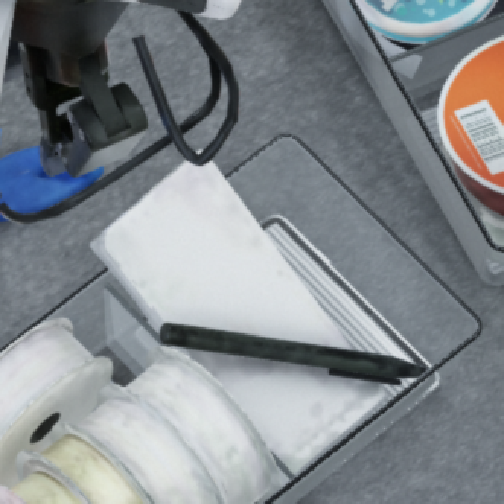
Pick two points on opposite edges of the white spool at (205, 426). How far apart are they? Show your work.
Real size ≈ 2.7 cm
Edge pixels: (187, 443), (235, 401)
Size in the image = √((235 - 187)² + (443 - 401)²) = 64 px
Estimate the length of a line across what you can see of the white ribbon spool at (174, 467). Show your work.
Real size ≈ 6.7 cm
Edge pixels: (90, 415), (222, 496)
Size in the image = √((222 - 90)² + (496 - 415)²) = 155 px
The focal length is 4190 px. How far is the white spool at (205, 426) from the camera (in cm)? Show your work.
Distance = focal length · real size / size in the image = 4190 · 2.7 / 64 = 176.8 cm
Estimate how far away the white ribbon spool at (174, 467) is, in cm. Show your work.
Distance = focal length · real size / size in the image = 4190 · 6.7 / 155 = 181.1 cm
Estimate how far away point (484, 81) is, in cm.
187.9
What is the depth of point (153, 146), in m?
1.679
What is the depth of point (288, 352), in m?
1.815
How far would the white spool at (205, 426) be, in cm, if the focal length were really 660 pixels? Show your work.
Distance = focal length · real size / size in the image = 660 · 2.7 / 64 = 27.8 cm
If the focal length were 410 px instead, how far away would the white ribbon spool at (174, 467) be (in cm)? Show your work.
Distance = focal length · real size / size in the image = 410 · 6.7 / 155 = 17.7 cm
